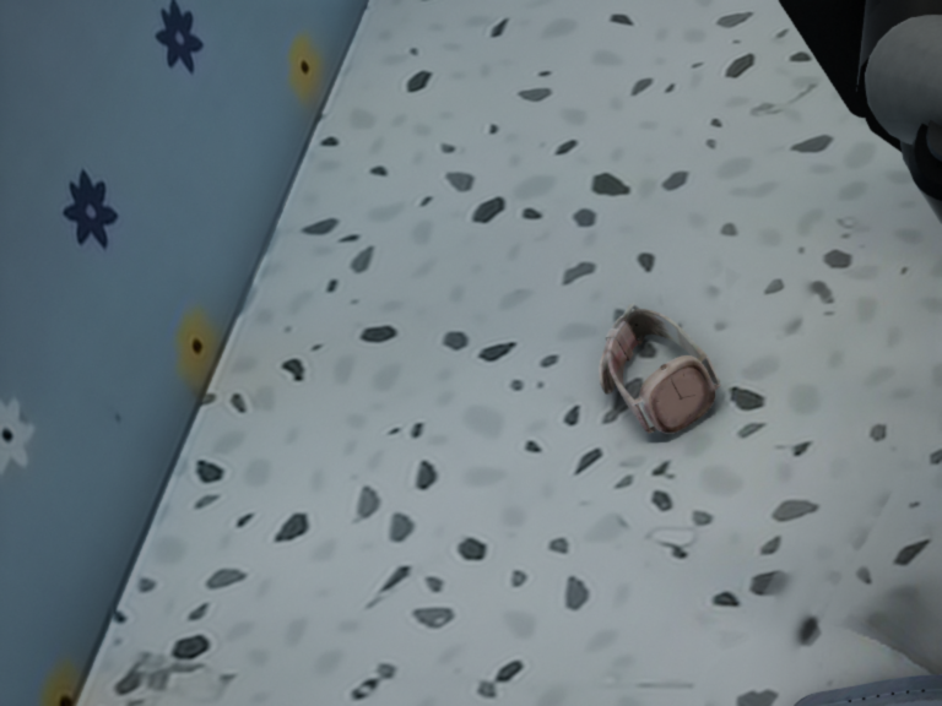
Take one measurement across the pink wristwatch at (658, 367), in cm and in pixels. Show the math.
True span ≈ 4.4 cm
Edge pixels: (626, 403), (689, 335)
Apparent span = √((689 − 626)² + (403 − 335)²) = 93 px
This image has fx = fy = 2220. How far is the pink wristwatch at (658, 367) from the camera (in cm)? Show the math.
Distance = focal length × true span / apparent span = 2220 × 4.4 / 93 = 105.0 cm
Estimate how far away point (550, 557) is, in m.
0.994
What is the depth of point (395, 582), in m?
1.011
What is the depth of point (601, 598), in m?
0.968
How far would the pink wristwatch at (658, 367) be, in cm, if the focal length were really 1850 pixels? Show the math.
Distance = focal length × true span / apparent span = 1850 × 4.4 / 93 = 87.5 cm
